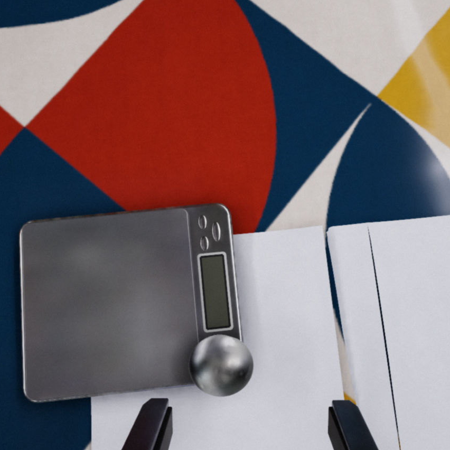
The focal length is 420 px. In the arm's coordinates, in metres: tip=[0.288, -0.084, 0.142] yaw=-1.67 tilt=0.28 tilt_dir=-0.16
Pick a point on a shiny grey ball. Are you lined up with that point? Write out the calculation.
Shiny grey ball: at (215, 358)
Spot straight below the gripper: (243, 376)
Gap right in the picture ~ -0.016 m
Gap up in the picture ~ 0.017 m
Picture right, in the arm's axes = (cos(yaw), sin(yaw)) = (cos(-1.67), sin(-1.67)) = (-0.099, -0.995)
Picture up, in the arm's axes = (-sin(yaw), cos(yaw)) = (0.995, -0.099)
Move = gap right * picture right + gap up * picture up = -0.016 * (-0.099, -0.995) + 0.017 * (0.995, -0.099) = (0.018, 0.014) m
Target = tip + move = (0.288, -0.084) + (0.018, 0.014) = (0.306, -0.070) m
Distance to move = sqrt(0.018**2 + 0.014**2) = 0.023 m
Lined up (within 0.02 m)? 0.023 >= 0.02, so no
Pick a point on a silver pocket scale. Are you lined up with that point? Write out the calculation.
Silver pocket scale: at (162, 294)
Spot straight below the gripper: (243, 376)
Gap right in the picture ~ -0.048 m
Gap up in the picture ~ 0.048 m
Picture right, in the arm's axes = (cos(yaw), sin(yaw)) = (cos(-1.67), sin(-1.67)) = (-0.099, -0.995)
Picture up, in the arm's axes = (-sin(yaw), cos(yaw)) = (0.995, -0.099)
Move = gap right * picture right + gap up * picture up = -0.048 * (-0.099, -0.995) + 0.048 * (0.995, -0.099) = (0.053, 0.043) m
Target = tip + move = (0.288, -0.084) + (0.053, 0.043) = (0.341, -0.041) m
Distance to move = sqrt(0.053**2 + 0.043**2) = 0.068 m
Lined up (within 0.02 m)? 0.068 >= 0.02, so no
